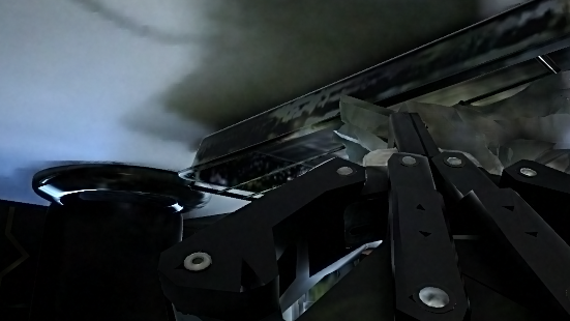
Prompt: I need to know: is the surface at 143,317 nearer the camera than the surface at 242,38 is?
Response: no

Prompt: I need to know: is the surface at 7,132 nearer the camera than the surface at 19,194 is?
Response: yes

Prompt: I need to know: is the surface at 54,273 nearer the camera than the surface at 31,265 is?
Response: yes

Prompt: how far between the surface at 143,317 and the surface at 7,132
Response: About 21.7 cm apart.

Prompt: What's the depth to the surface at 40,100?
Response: The surface at 40,100 sits about 25.8 cm away.

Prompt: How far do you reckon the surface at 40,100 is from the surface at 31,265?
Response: I'd say 33.9 cm.

